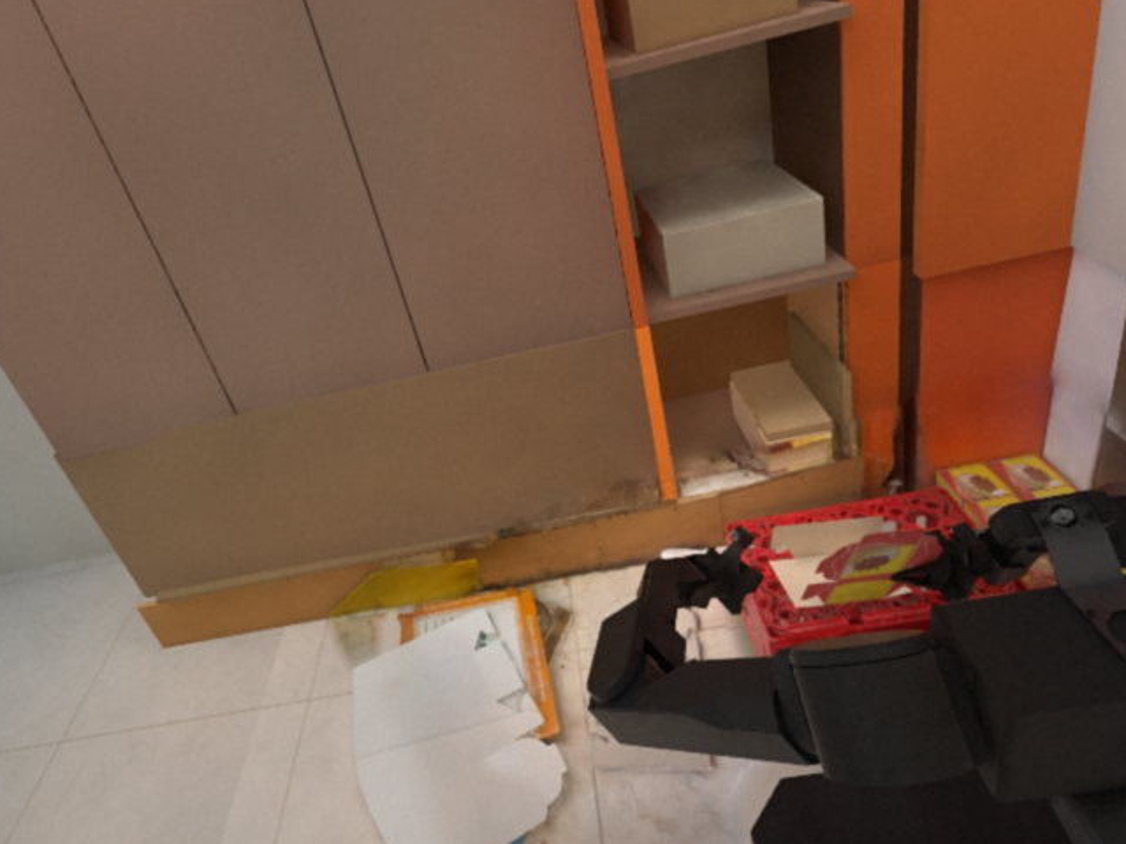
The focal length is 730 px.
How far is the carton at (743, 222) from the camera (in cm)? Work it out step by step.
Real span: about 38.8 cm
Opposite edges: (642, 245), (823, 204)
Span in pixels = sqrt((823 - 642)^2 + (245 - 204)^2) = 186 px
Distance from the camera = focal length * real span / span in pixels = 730 * 38.8 / 186 = 152.3 cm
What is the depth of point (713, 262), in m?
1.449
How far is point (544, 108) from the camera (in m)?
1.262
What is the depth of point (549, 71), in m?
1.234
